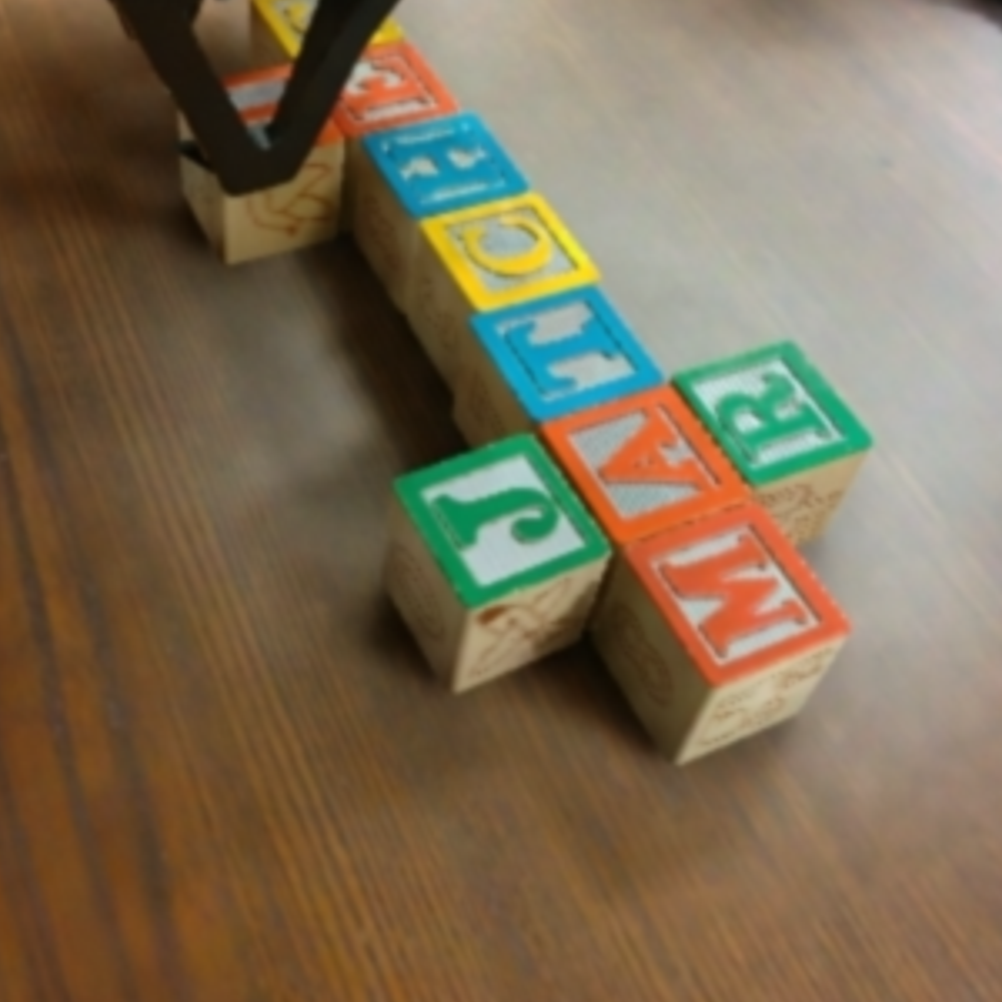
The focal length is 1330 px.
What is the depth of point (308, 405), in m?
0.29
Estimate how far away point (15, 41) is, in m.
0.36
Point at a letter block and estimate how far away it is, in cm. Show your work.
Position in the image: (499, 389)
Edge pixels: (454, 399), (627, 326)
Apparent span = √((627 − 454)² + (399 − 326)²) = 188 px
Actual span ≈ 4.0 cm
Distance from the camera = focal length × actual span ÷ apparent span = 1330 × 4.0 ÷ 188 = 28.3 cm
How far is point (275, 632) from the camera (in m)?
0.25
